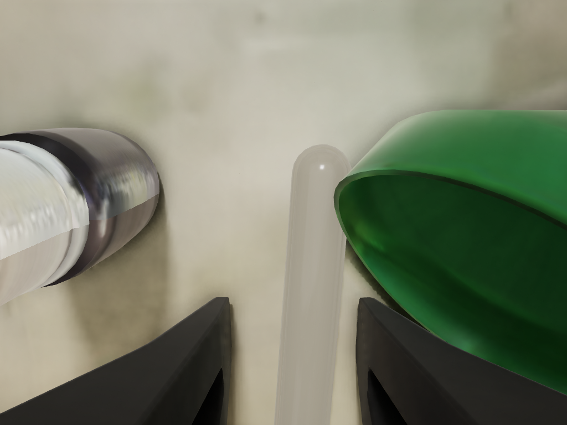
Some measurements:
i need the depth for the translucent plastic test tube @ (x=308, y=254)
[cm] Answer: 9.7 centimeters.
What distance separates the spot at (x=260, y=386) from the camera in cm? Answer: 11.3 centimeters.
How long would a straight line from the translucent plastic test tube @ (x=308, y=254) to the dark dropper bottle @ (x=112, y=190) be in cm? Answer: 3.7 centimeters.
